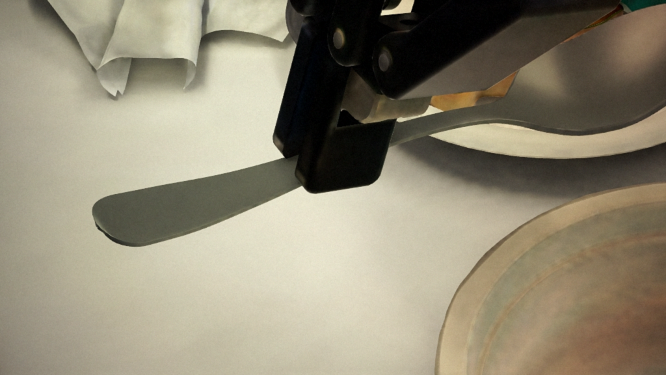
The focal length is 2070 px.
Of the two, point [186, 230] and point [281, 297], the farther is point [281, 297].
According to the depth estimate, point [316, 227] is 64 centimeters from the camera.
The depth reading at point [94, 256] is 63 centimeters.
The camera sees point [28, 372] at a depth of 59 centimeters.
